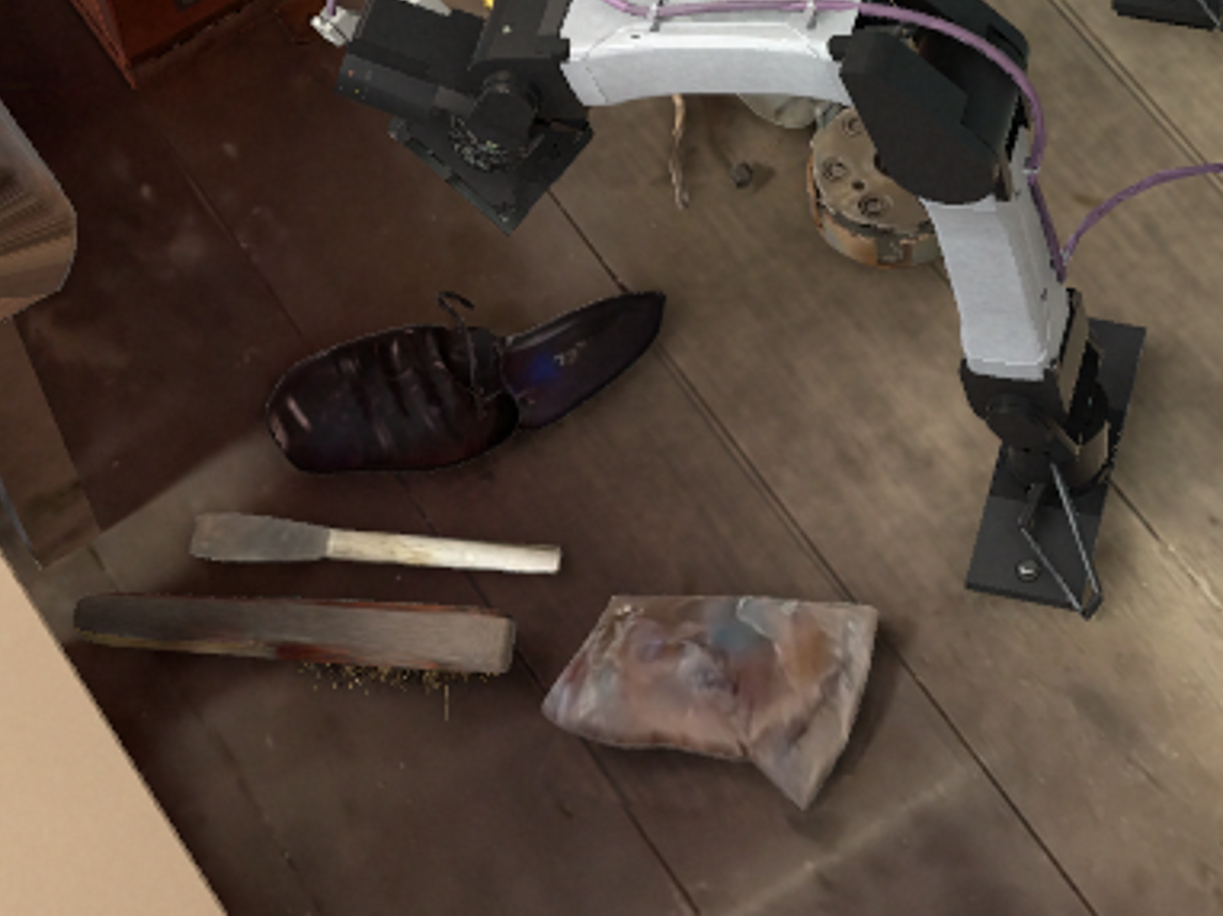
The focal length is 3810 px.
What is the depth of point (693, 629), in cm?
237.6
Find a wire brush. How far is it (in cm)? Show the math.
Location: (126, 626)
Opposite edges: (74, 630), (512, 653)
Span in the image = √((512 - 74)² + (653 - 630)²) = 439 px
Physical span ≈ 28.5 cm
Distance = focal length · physical span / span in the image = 3810 · 28.5 / 439 = 247.3 cm
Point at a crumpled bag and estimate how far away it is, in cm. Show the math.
Location: (673, 693)
Opposite edges: (595, 629), (855, 714)
Span in the image = √((855 - 595)² + (714 - 629)²) = 274 px
Physical span ≈ 17.0 cm
Distance = focal length · physical span / span in the image = 3810 · 17.0 / 274 = 236.4 cm
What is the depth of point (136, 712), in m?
2.44
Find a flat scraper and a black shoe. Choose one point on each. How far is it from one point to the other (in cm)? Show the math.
Flat scraper: at (308, 539), depth ≈ 247.9 cm
Black shoe: at (520, 379), depth ≈ 251.3 cm
Gap across the image ≈ 17.2 cm
Depth gap = 251.3 - 247.9 = 3.4 cm
Total distance = √(gap across the image² + depth gap²) = √(17.2² + 3.4²) = 17.5 cm
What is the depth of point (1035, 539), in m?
2.41
